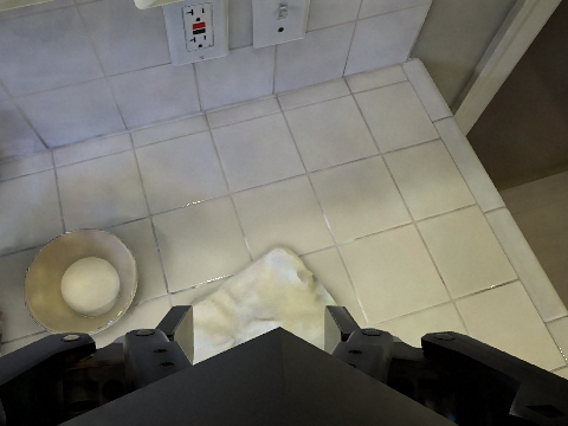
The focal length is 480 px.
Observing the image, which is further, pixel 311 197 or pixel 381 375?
pixel 311 197

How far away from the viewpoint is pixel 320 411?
1.59 inches

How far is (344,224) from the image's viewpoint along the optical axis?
650mm

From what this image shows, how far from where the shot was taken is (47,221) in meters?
0.627

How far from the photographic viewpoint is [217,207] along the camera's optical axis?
2.133 feet

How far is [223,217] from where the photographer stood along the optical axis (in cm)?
64.5

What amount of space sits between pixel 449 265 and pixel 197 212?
336 millimetres

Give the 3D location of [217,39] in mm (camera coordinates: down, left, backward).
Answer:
(-212, 82, -590)

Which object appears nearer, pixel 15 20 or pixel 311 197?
pixel 15 20

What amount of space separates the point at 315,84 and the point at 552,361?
0.485 metres

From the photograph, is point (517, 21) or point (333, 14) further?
point (517, 21)

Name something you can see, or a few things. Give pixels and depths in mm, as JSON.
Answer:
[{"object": "cream-white bowl", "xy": [46, 272], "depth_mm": 560}]

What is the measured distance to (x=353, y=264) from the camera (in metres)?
0.627

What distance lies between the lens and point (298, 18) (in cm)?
60.4

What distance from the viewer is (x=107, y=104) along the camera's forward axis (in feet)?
2.079

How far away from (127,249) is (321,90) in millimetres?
381

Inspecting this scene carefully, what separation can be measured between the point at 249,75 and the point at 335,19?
0.446 ft

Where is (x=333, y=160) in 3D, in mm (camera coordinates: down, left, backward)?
(-75, -69, -692)
